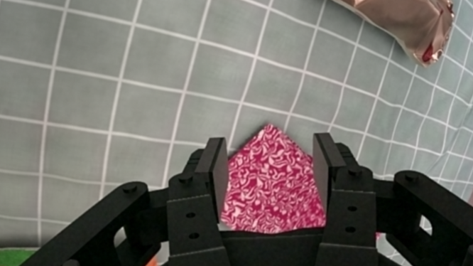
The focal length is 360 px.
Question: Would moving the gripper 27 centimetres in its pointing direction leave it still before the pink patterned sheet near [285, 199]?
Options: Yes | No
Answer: No

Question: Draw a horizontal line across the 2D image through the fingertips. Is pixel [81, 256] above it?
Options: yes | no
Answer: no

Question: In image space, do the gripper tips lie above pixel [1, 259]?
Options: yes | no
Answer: yes

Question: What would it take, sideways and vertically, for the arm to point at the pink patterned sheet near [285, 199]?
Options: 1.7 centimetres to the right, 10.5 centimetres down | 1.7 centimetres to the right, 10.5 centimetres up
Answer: 1.7 centimetres to the right, 10.5 centimetres down

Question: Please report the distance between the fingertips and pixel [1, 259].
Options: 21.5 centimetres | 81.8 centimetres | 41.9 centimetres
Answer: 21.5 centimetres

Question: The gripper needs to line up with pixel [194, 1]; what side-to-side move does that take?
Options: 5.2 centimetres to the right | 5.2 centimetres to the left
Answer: 5.2 centimetres to the left

